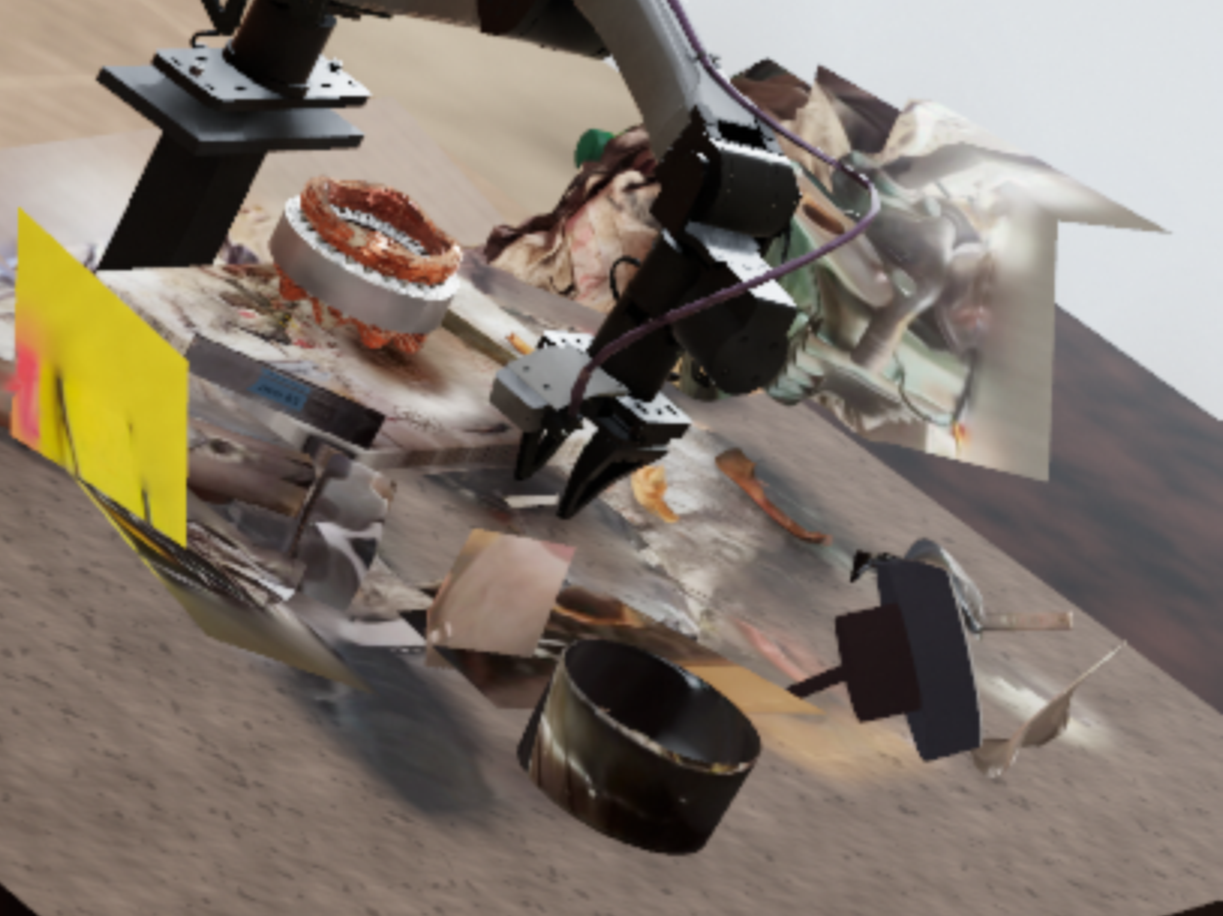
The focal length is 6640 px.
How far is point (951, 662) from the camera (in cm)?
430.5
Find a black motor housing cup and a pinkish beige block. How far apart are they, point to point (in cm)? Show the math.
Black motor housing cup: pixel (614, 782), depth ≈ 404.6 cm
Pinkish beige block: pixel (497, 596), depth ≈ 414.0 cm
Difference in the image plane ≈ 13.3 cm
Depth difference = 414.0 − 404.6 = 9.4 cm
Distance = √(difference in the image plane² + depth difference²) = √(13.3² + 9.4²) = 16.3 cm
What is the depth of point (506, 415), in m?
4.407
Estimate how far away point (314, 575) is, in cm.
417.2
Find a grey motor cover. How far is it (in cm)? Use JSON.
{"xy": [936, 674], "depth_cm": 430.6}
